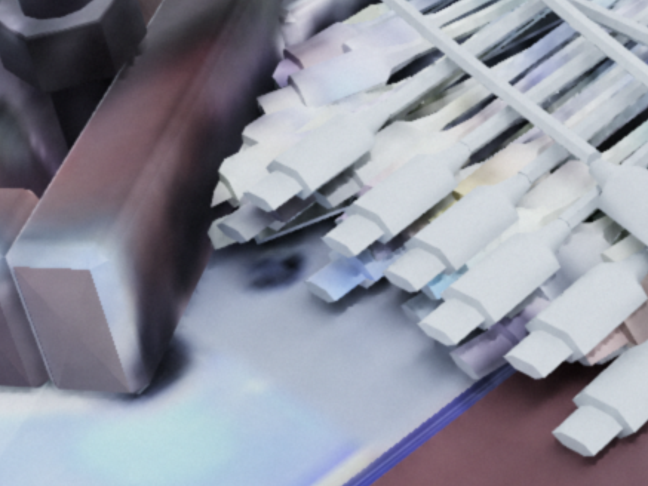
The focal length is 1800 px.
(1) How far does the camera sit from the white cable at pixel (353,138)? Use a full sentence.
Solution: Looking through the camera, the white cable at pixel (353,138) is about 25.9 centimeters away.
(2) From the camera, how far is pixel (638,292)? Use a full sentence.
Solution: The camera sees pixel (638,292) at a depth of 23.3 centimeters.
(3) whats closer to the camera pixel (242,12) or pixel (546,449)
Use a full sentence.
Solution: Of pixel (242,12) and pixel (546,449), the one in front from the camera's view is pixel (546,449).
(4) Where along the depth axis is pixel (261,335), counting from the camera? Use a full sentence.
Solution: The camera sees pixel (261,335) at a depth of 25.3 centimeters.
(5) how far apart the white cable at pixel (353,138) and pixel (546,449)
Use a full sentence.
Solution: The distance from the white cable at pixel (353,138) to pixel (546,449) is 5.6 centimeters.
(6) What's the straight distance from pixel (567,197) over to pixel (31,311)? Use a full sentence.
Solution: The estimated distance from pixel (31,311) to pixel (567,197) is 7.5 centimeters.
